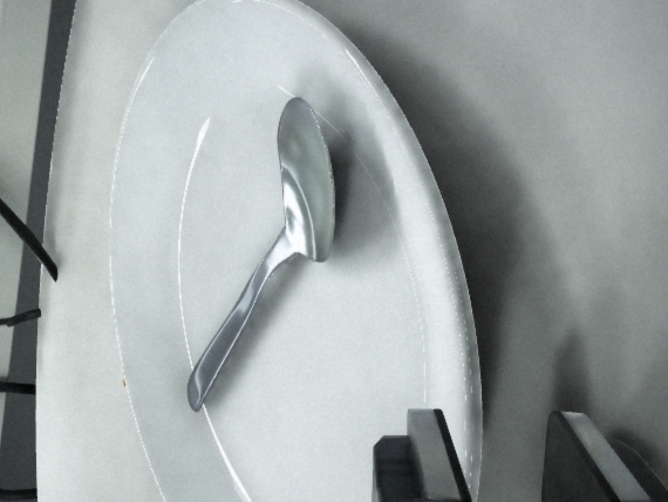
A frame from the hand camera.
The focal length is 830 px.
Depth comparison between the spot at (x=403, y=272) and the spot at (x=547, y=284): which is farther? The spot at (x=403, y=272).
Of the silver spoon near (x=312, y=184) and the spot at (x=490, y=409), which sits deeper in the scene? The silver spoon near (x=312, y=184).
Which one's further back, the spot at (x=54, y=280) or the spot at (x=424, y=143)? The spot at (x=54, y=280).
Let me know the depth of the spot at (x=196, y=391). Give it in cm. Roughly 28.7 cm.
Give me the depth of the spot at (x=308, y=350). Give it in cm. Roughly 23.7 cm.
